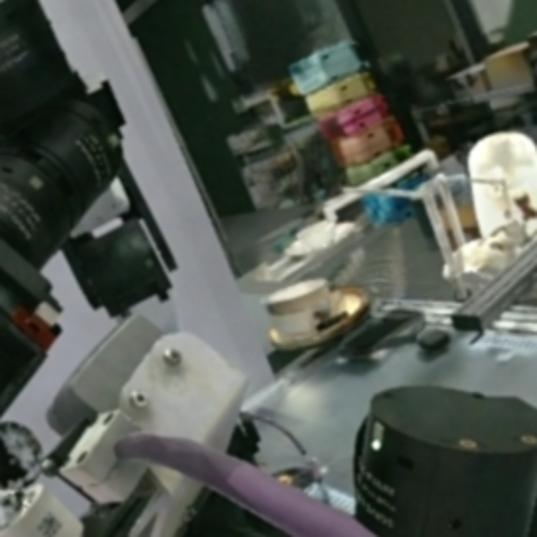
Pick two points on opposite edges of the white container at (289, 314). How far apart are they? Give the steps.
Actual size: about 12.2 cm
Opposite edges: (268, 321), (330, 300)
Size in the image = sqrt((330 - 268)^2 + (321 - 300)^2) = 65 px
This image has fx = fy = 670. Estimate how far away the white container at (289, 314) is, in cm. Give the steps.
Depth = focal length * actual size / size in the image = 670 * 12.2 / 65 = 125.8 cm
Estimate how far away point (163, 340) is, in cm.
20.7
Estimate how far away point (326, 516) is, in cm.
9.2
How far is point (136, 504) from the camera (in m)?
0.23
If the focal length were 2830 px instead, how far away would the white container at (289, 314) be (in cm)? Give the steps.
Depth = focal length * actual size / size in the image = 2830 * 12.2 / 65 = 531.2 cm
